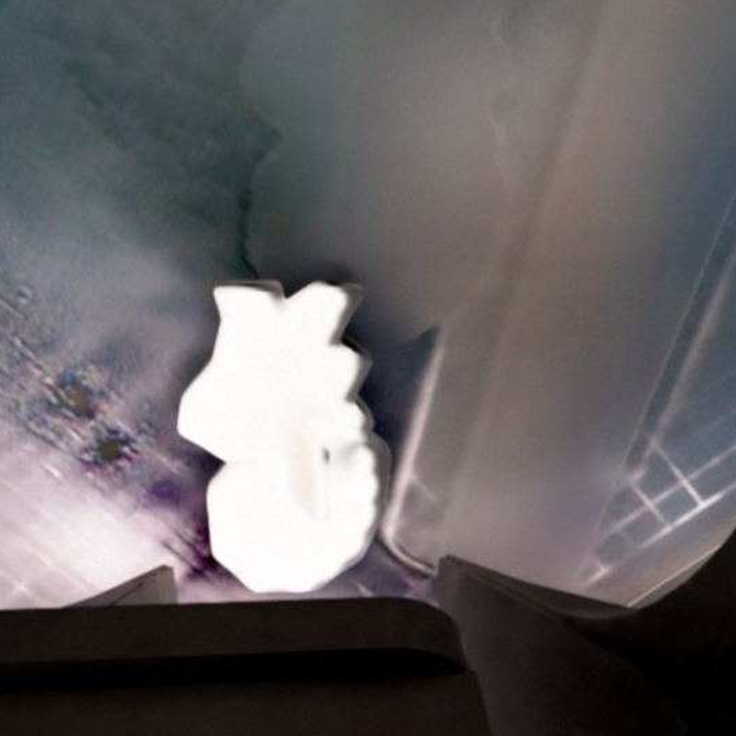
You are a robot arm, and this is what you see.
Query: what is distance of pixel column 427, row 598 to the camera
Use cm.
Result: It's roughly 19.6 centimetres from the lens.
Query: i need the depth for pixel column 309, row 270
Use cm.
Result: Approximately 14.5 centimetres.
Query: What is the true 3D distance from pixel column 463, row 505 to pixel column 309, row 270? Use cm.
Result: I get 7.5 centimetres.
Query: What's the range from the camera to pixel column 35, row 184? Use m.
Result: About 0.128 metres from the camera.
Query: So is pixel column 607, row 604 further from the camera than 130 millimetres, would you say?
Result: no
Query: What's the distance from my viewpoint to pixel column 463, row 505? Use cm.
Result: 18.2 centimetres.
